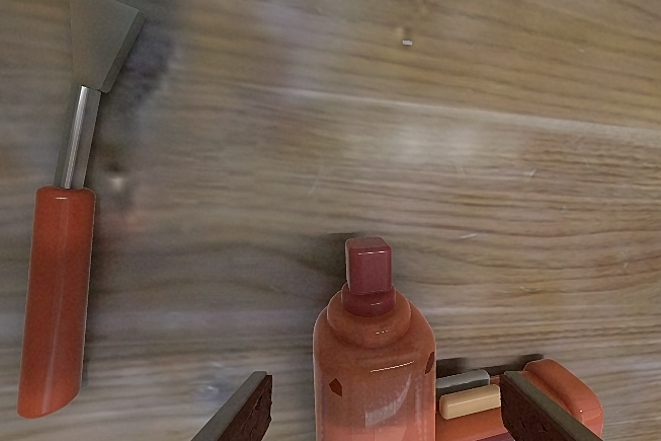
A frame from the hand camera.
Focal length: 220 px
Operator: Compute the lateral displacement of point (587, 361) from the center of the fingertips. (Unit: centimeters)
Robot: 14.2 cm to the right.
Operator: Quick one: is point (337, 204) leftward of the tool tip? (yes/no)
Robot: Yes.
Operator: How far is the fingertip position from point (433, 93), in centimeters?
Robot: Around 12.7 cm to point (433, 93).
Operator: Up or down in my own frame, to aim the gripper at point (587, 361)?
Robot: In the gripper's own frame, the vertical direction toward point (587, 361) is down.
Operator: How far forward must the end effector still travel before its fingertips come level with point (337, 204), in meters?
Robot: 0.018 m.
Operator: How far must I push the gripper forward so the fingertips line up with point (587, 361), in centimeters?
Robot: About 7.4 cm.
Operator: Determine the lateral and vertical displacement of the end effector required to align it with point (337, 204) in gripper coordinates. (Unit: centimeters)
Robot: Shift 2.1 cm to the left and 7.5 cm up.
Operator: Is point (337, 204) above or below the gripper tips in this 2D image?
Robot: In the 2D image, point (337, 204) is above the gripper tips.
